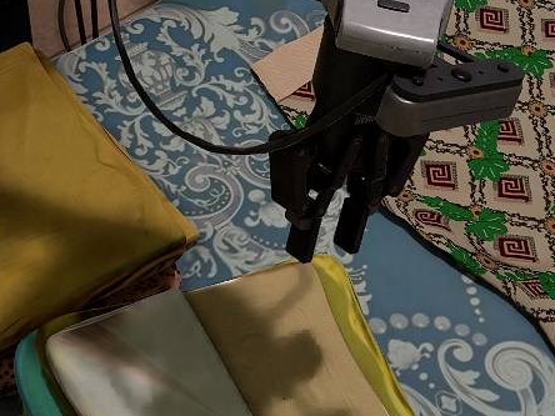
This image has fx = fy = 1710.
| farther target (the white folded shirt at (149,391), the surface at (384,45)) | white folded shirt at (149,391) |
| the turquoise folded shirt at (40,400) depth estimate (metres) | 1.33 |
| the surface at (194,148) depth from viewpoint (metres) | 1.64 |
